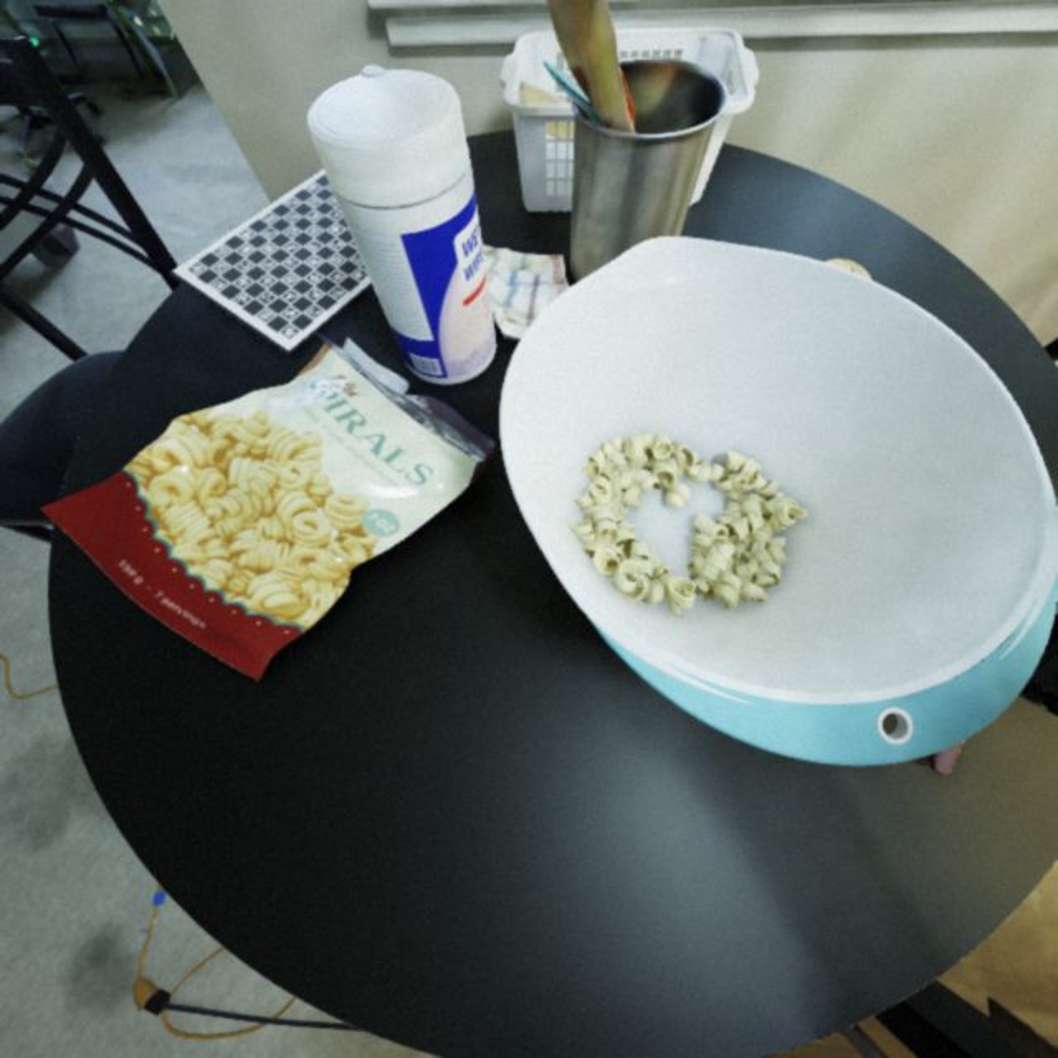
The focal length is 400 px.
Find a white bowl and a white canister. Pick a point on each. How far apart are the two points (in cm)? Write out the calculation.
White bowl: at (810, 668), depth: about 19.8 cm
White canister: at (443, 266), depth: about 32.5 cm
Gap across the image: about 35.5 cm
Depth gap = 32.5 - 19.8 = 12.7 cm
Straight-line distance = sqrt(gap across the image^2 + depth gap^2) = sqrt(35.5^2 + 12.7^2) = 37.7 cm
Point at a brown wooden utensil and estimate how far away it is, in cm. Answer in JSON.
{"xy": [581, 50], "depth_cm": 29.8}
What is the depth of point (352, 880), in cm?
27.5
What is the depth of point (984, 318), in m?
0.451
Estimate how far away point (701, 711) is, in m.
0.168
